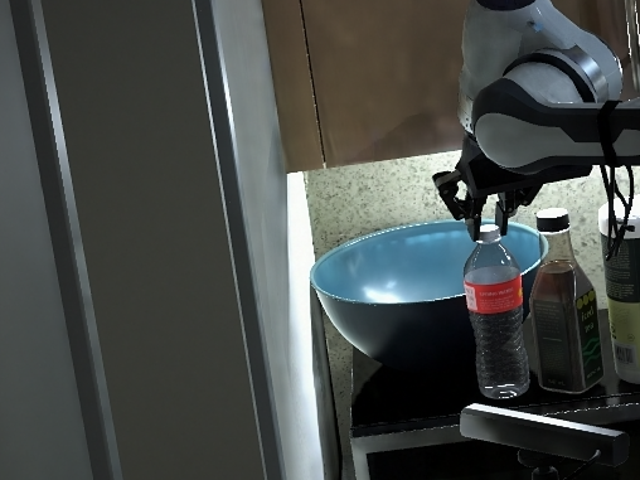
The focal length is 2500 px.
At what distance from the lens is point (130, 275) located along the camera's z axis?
7.014 ft

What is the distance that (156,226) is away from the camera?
2123 millimetres

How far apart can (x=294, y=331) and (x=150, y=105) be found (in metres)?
0.66

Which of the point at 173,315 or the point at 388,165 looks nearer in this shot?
the point at 173,315

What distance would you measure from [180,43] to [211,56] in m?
0.04

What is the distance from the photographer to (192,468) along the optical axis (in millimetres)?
2194

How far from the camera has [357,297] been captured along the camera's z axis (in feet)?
10.37

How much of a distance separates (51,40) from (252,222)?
0.35m

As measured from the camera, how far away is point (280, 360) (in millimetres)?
2472

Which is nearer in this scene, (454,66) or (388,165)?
(454,66)

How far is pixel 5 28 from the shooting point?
3.746 ft

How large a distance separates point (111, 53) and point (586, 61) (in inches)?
26.21

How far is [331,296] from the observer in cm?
298.7

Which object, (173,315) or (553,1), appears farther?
(553,1)

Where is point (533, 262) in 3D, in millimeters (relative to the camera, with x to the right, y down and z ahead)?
(265, 28, 3105)

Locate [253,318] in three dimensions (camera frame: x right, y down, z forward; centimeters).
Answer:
(-5.7, 6.8, 217.3)

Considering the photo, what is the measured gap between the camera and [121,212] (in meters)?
2.12
